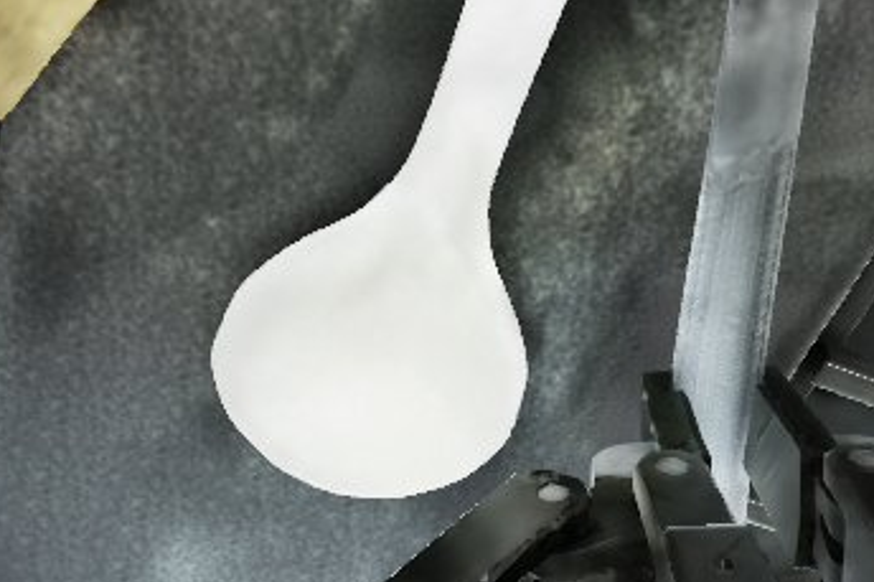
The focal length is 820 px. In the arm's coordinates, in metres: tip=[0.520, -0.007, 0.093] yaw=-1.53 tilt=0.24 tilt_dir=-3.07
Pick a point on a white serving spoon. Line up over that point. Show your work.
White serving spoon: pixel (331, 357)
Spot straight below the gripper: (654, 255)
Error right in the picture ≈ -0.092 m
Error up in the picture ≈ -0.023 m
Picture right, in the arm's axes = (cos(yaw), sin(yaw)) = (cos(-1.53), sin(-1.53)) = (0.041, -0.999)
Picture up, in the arm's axes = (-sin(yaw), cos(yaw)) = (0.999, 0.041)
Move = error right × picture right + error up × picture up = -0.092 × (0.041, -0.999) + (-0.023) × (0.999, 0.041) = (-0.027, 0.091) m
Goal = tip + move = (0.520, -0.007) + (-0.027, 0.091) = (0.493, 0.084) m
Distance to move = √((-0.027)² + 0.091²) = 0.095 m
Already lined up (within 0.02 m)? 0.095 ≥ 0.02, so no
